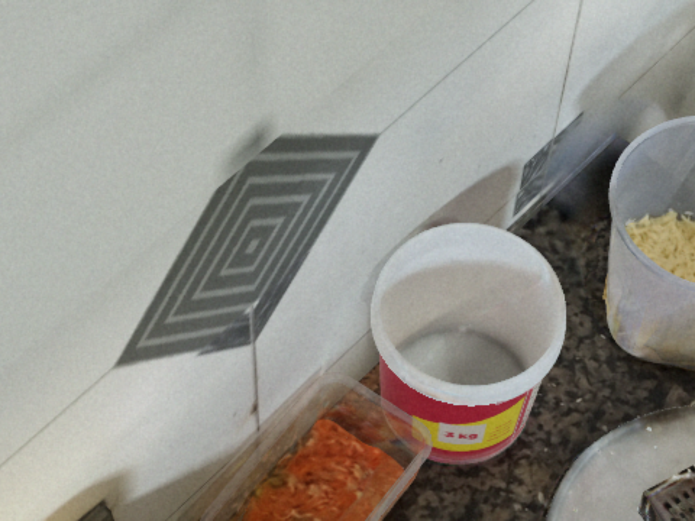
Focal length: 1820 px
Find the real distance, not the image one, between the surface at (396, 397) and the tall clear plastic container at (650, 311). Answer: 0.26 metres
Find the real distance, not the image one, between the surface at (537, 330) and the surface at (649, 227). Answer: 0.20 metres
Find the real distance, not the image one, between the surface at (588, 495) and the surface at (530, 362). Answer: 0.15 metres
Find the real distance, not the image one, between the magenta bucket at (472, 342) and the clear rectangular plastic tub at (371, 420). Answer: 0.16 metres
